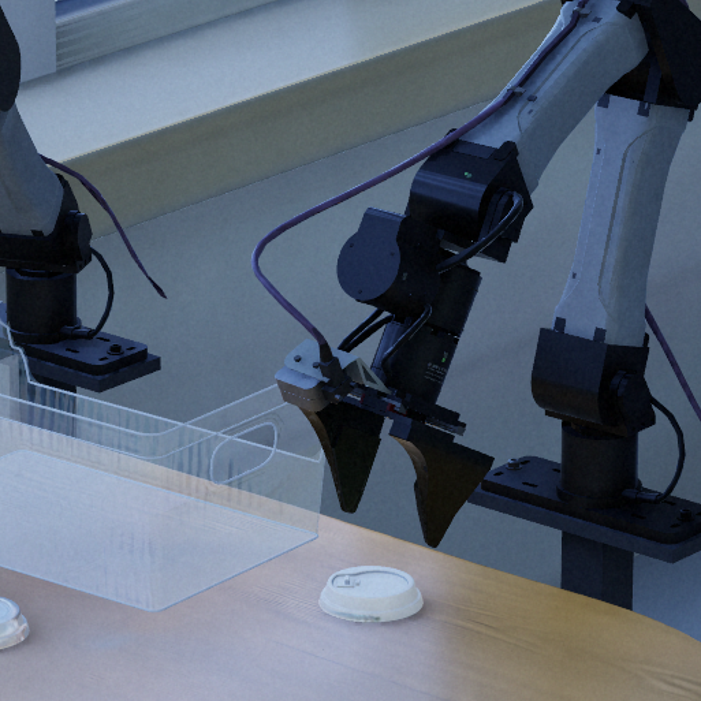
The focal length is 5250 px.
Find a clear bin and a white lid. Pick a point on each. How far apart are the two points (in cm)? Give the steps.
Clear bin: pixel (150, 511), depth ≈ 404.7 cm
White lid: pixel (386, 588), depth ≈ 409.0 cm
Gap in the image plane ≈ 19.2 cm
Depth gap = 409.0 − 404.7 = 4.3 cm
Distance = √(gap in the image plane² + depth gap²) = √(19.2² + 4.3²) = 19.7 cm
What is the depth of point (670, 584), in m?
5.71
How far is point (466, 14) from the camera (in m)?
5.35
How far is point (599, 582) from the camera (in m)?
4.26
